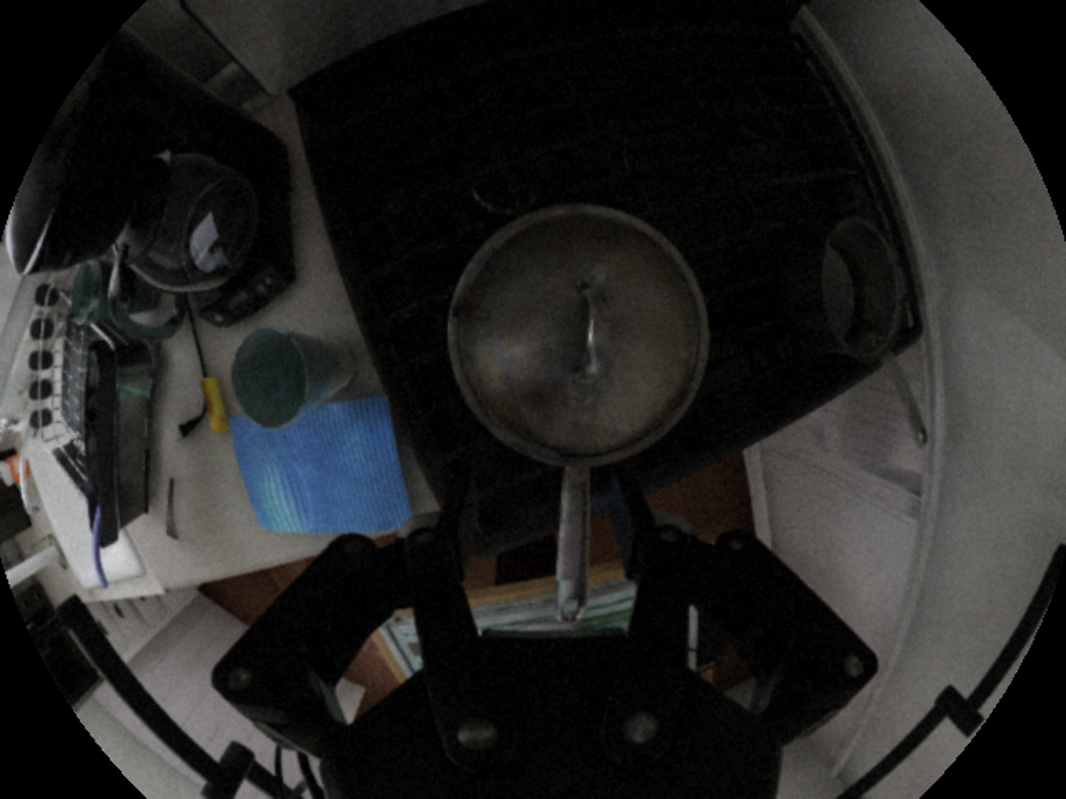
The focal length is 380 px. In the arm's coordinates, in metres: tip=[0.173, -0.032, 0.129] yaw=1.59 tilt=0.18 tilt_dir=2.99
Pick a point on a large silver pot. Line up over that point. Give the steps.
Large silver pot: at (565, 583)
Where the gripper would land: (533, 413)
Error right in the picture ≈ 0.026 m
Error up in the picture ≈ -0.144 m
Picture right, in the arm's axes = (cos(yaw), sin(yaw)) = (cos(1.59), sin(1.59)) = (-0.019, 1.000)
Picture up, in the arm's axes = (-sin(yaw), cos(yaw)) = (-1.000, -0.019)
Move = error right × picture right + error up × picture up = 0.026 × (-0.019, 1.000) + (-0.144) × (-1.000, -0.019) = (0.144, 0.029) m
New position = tip + move = (0.173, -0.032) + (0.144, 0.029) = (0.317, -0.003) m
Length of the move = √(0.144² + 0.029²) = 0.147 m
Lined up already (within 0.02 m)? 0.147 ≥ 0.02, so no
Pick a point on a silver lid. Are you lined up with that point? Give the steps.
Silver lid: at (578, 335)
Where the gripper would land: (533, 413)
Error right in the picture ≈ 0.032 m
Error up in the picture ≈ 0.056 m
Picture right, in the arm's axes = (cos(yaw), sin(yaw)) = (cos(1.59), sin(1.59)) = (-0.019, 1.000)
Picture up, in the arm's axes = (-sin(yaw), cos(yaw)) = (-1.000, -0.019)
Move = error right × picture right + error up × picture up = 0.032 × (-0.019, 1.000) + 0.056 × (-1.000, -0.019) = (-0.057, 0.031) m
New position = tip + move = (0.173, -0.032) + (-0.057, 0.031) = (0.116, -0.001) m
Length of the move = √((-0.057)² + 0.031²) = 0.065 m
Lined up (within 0.02 m)? 0.065 ≥ 0.02, so no
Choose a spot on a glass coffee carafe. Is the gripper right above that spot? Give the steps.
Glass coffee carafe: at (157, 250)
Where the gripper would land: (533, 413)
Error right in the picture ≈ -0.341 m
Error up in the picture ≈ 0.156 m
Picture right, in the arm's axes = (cos(yaw), sin(yaw)) = (cos(1.59), sin(1.59)) = (-0.019, 1.000)
Picture up, in the arm's axes = (-sin(yaw), cos(yaw)) = (-1.000, -0.019)
Move = error right × picture right + error up × picture up = -0.341 × (-0.019, 1.000) + 0.156 × (-1.000, -0.019) = (-0.150, -0.344) m
New position = tip + move = (0.173, -0.032) + (-0.150, -0.344) = (0.023, -0.376) m
Length of the move = √((-0.150)² + (-0.344)²) = 0.375 m
Lined up (within 0.02 m)? 0.375 ≥ 0.02, so no
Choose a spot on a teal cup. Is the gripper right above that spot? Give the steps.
Teal cup: at (275, 365)
Where the gripper would land: (533, 413)
Error right in the picture ≈ -0.259 m
Error up in the picture ≈ 0.036 m
Picture right, in the arm's axes = (cos(yaw), sin(yaw)) = (cos(1.59), sin(1.59)) = (-0.019, 1.000)
Picture up, in the arm's axes = (-sin(yaw), cos(yaw)) = (-1.000, -0.019)
Move = error right × picture right + error up × picture up = -0.259 × (-0.019, 1.000) + 0.036 × (-1.000, -0.019) = (-0.031, -0.260) m
New position = tip + move = (0.173, -0.032) + (-0.031, -0.260) = (0.142, -0.292) m
Length of the move = √((-0.031)² + (-0.260)²) = 0.262 m
Lined up (within 0.02 m)? 0.262 ≥ 0.02, so no
